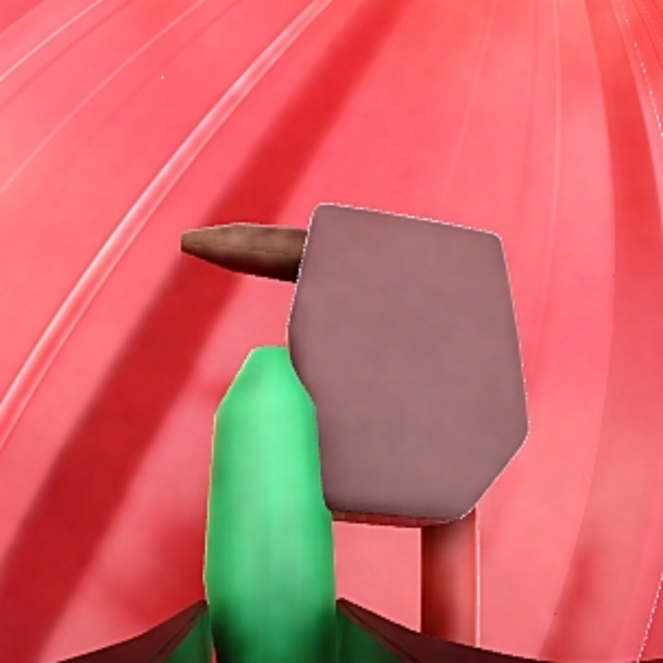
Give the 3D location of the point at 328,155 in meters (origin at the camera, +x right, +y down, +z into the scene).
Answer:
(0.000, -0.096, 0.256)

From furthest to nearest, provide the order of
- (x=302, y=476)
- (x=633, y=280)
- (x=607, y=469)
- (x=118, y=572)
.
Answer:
(x=633, y=280) → (x=607, y=469) → (x=118, y=572) → (x=302, y=476)

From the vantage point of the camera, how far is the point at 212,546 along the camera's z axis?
8.6 cm

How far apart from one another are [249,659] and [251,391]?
5.4 cm

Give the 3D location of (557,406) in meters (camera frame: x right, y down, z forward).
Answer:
(0.115, 0.037, 0.227)

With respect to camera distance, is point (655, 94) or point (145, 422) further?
point (655, 94)

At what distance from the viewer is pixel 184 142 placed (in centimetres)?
23.9

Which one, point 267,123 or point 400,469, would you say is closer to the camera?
point 400,469

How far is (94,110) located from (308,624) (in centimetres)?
27.7

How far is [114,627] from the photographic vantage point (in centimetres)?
14.6

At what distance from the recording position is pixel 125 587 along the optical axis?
15.3cm

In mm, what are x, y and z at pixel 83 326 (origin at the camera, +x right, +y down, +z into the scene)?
(-92, -2, 164)

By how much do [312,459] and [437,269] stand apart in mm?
59

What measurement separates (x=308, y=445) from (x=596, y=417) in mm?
199

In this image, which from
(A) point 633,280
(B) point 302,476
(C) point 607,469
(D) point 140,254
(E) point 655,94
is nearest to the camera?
(B) point 302,476

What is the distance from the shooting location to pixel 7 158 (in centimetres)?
21.4

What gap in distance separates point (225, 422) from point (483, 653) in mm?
67

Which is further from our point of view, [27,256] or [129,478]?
[27,256]

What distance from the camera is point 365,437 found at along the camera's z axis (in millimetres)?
100

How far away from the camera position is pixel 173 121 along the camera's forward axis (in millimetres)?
246

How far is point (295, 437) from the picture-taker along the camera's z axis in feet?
0.309

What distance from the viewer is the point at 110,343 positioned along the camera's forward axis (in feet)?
0.538

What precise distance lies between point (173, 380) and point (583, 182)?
11.78 inches
